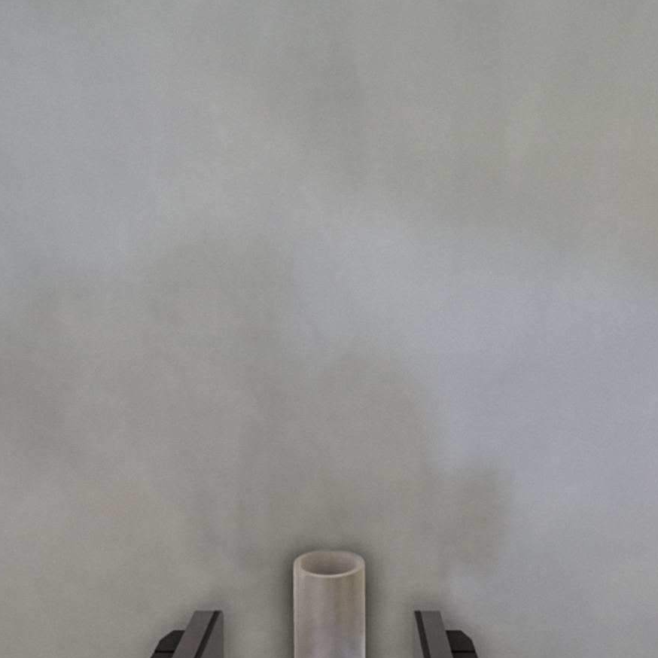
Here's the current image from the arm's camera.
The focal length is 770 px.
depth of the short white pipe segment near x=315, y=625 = 204 millimeters
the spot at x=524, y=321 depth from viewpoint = 212 millimeters
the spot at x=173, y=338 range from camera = 218 millimeters
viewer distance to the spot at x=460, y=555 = 219 millimeters
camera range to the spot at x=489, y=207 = 210 millimeters
